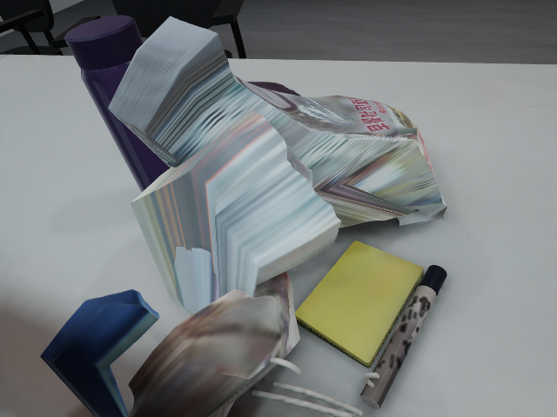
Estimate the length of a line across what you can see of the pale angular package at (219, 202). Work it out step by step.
Real size: about 9.5 cm
Endpoints: (190, 158), (270, 278)
Apparent size = sqrt((270 - 190)^2 + (278 - 158)^2) = 144 px
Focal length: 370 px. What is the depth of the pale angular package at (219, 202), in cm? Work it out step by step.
Depth = focal length * real size / apparent size = 370 * 9.5 / 144 = 24.4 cm
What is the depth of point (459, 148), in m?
0.452
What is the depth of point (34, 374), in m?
0.317
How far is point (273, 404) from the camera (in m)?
0.271
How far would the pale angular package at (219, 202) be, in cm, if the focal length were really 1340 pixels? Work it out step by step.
Depth = focal length * real size / apparent size = 1340 * 9.5 / 144 = 88.4 cm
